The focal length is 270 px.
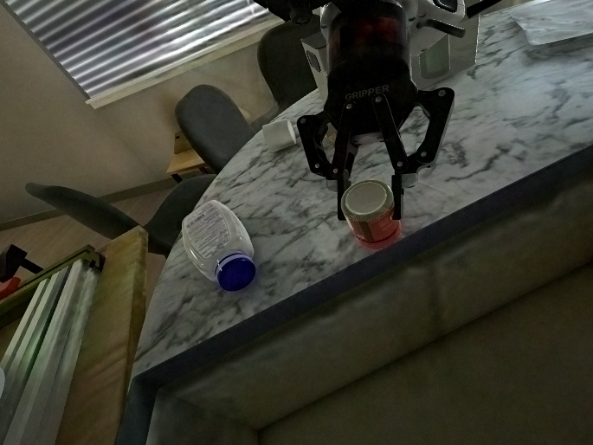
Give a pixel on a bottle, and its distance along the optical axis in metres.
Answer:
[223,231], 0.305 metres

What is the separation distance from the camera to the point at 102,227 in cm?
74.1

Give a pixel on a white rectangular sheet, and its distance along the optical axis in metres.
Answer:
(537, 21), 0.432 metres

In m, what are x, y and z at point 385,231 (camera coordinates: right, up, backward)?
(0.077, -0.007, -0.223)

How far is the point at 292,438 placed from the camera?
0.186 meters

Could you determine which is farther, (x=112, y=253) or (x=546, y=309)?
(x=112, y=253)

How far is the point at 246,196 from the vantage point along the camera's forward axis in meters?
0.417

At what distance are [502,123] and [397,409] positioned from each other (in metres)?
0.335

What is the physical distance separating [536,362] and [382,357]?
9.0 cm

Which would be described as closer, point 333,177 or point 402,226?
point 333,177

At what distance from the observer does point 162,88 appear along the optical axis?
175.9 centimetres

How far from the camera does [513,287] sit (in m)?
0.172

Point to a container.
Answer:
[363, 197]

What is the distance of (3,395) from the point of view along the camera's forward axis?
312mm

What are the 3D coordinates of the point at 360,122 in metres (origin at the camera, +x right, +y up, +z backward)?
(0.058, 0.089, -0.227)

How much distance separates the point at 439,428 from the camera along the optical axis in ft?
0.520

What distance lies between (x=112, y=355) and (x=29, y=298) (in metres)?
0.257

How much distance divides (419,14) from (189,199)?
3.535ft

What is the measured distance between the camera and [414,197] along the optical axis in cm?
28.4

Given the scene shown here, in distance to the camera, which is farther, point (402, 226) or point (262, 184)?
point (262, 184)

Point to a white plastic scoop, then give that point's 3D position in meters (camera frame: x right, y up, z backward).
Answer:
[283,132], at (-0.019, 0.155, -0.446)
